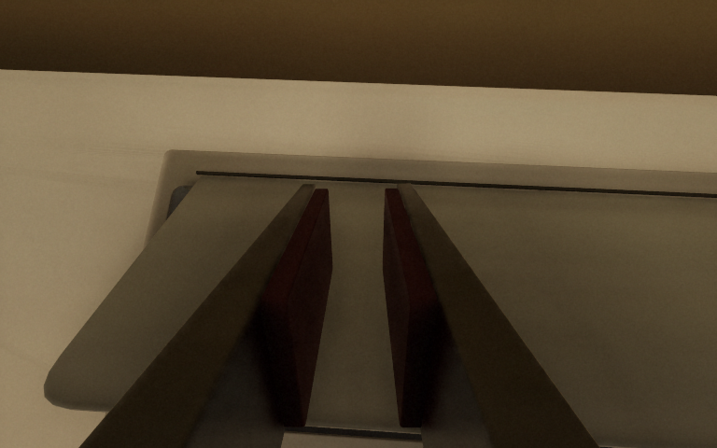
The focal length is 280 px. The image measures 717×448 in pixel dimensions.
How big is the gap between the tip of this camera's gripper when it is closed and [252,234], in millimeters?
67

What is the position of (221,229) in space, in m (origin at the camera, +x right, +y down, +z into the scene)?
(-0.060, 0.002, 0.125)

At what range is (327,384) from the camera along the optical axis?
0.08 m

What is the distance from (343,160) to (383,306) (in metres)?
0.09

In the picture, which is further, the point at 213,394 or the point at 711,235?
the point at 711,235

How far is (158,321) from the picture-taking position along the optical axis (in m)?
0.09

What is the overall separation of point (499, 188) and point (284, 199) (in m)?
0.11

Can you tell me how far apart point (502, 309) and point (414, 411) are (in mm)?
74

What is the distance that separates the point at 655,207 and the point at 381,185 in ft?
0.45

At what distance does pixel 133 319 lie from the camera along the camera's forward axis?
0.09 metres

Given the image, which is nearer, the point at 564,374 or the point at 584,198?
the point at 564,374

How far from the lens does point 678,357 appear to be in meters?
0.09

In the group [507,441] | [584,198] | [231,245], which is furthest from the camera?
[584,198]

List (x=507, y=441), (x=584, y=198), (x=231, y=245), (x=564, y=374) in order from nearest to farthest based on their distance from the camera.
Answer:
(x=507, y=441) → (x=564, y=374) → (x=231, y=245) → (x=584, y=198)

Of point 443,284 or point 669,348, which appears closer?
point 443,284

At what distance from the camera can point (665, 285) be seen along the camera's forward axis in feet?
0.35

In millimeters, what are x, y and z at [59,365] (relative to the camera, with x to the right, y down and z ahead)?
(-88, 42, 83)

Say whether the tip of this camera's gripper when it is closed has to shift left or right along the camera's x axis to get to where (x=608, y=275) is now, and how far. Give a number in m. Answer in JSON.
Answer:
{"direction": "right", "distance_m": 0.097}

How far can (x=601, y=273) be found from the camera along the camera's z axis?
0.11 meters

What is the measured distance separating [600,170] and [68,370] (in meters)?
0.23

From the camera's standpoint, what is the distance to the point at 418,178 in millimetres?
151

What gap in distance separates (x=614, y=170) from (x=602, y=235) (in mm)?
50

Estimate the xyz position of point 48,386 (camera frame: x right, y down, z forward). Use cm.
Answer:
(-8.7, 4.6, 7.9)

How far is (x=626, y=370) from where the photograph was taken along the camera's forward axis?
0.279 feet

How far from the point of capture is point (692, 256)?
118 millimetres

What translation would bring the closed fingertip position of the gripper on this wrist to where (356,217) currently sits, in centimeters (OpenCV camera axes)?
(-0.1, -0.5, 5.8)

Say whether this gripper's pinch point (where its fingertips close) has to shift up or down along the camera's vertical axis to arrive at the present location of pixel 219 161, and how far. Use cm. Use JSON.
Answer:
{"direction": "up", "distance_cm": 3.6}
